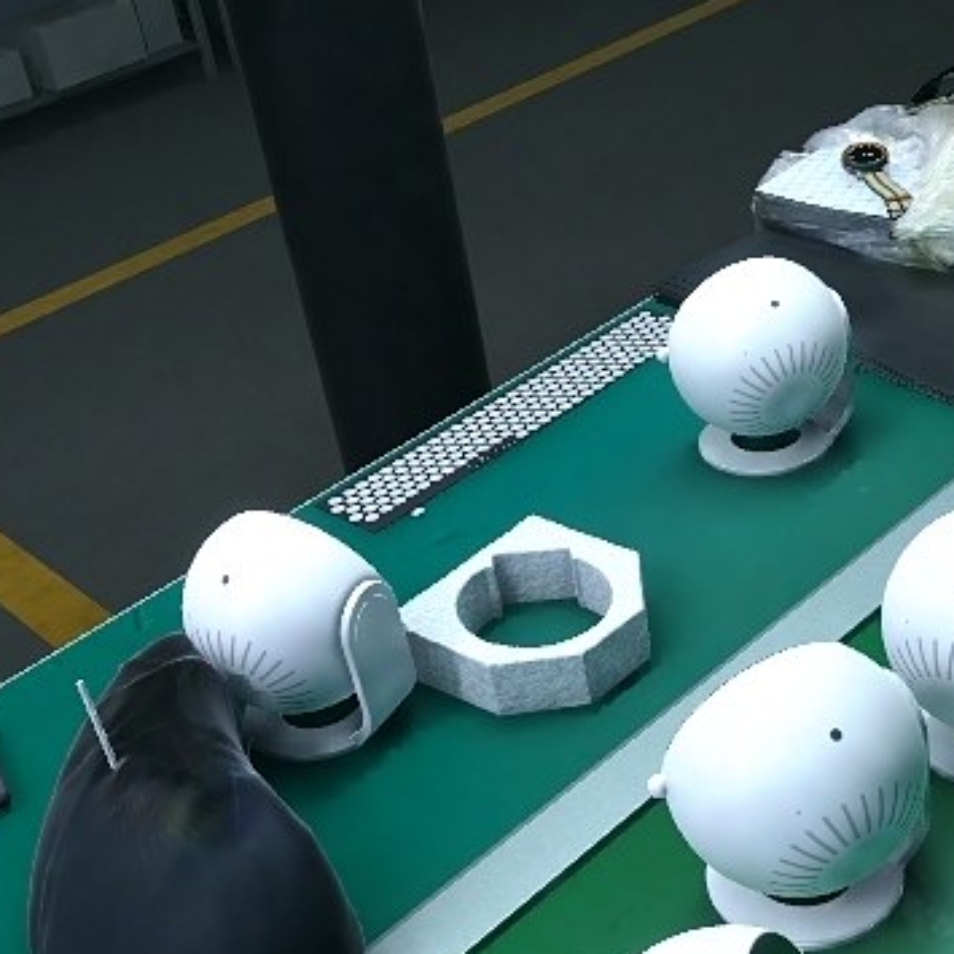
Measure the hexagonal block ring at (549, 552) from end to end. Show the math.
True size ≈ 13.4 cm
Edge pixels: (443, 692), (639, 554)
Apparent size = √((639 - 443)² + (692 - 554)²) = 240 px
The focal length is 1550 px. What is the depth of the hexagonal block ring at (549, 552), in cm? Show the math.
Depth = focal length · true size / apparent size = 1550 · 13.4 / 240 = 86.5 cm
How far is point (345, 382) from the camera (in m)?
1.403
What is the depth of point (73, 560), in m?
2.502
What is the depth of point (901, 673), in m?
0.711
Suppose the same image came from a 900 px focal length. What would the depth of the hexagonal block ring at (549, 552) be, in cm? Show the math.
Depth = focal length · true size / apparent size = 900 · 13.4 / 240 = 50.2 cm
